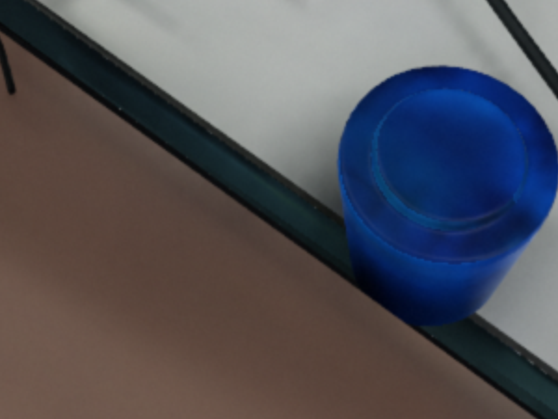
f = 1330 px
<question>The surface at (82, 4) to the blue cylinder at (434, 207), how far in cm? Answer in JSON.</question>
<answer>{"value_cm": 9.7}</answer>
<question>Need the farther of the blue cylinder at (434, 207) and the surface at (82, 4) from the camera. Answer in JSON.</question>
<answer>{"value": "surface at (82, 4)"}</answer>
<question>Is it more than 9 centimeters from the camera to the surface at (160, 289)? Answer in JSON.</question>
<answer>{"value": true}</answer>
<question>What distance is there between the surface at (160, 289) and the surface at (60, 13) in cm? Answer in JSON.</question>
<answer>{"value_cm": 7.9}</answer>
